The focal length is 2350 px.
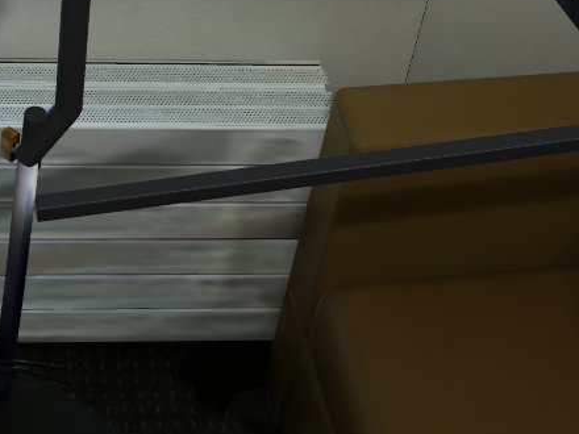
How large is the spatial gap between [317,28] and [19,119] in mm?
414

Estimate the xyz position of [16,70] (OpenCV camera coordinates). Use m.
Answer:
(-0.352, -0.189, 3.012)

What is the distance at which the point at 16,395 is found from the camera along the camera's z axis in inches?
98.40

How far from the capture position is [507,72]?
3.182 metres

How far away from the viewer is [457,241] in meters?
3.090

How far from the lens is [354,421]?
9.770 ft

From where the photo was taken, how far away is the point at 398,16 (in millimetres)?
3073

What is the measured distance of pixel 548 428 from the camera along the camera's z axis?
2983mm

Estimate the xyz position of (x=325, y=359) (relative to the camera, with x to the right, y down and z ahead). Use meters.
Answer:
(0.047, 0.186, 3.075)

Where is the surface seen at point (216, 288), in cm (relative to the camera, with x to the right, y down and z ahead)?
(-10.1, 9.9, 323.9)

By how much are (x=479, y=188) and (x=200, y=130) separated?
1.194ft

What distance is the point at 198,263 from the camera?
319.4 cm

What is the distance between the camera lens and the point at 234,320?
10.817 feet

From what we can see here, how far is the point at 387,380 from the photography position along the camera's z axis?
299.2cm
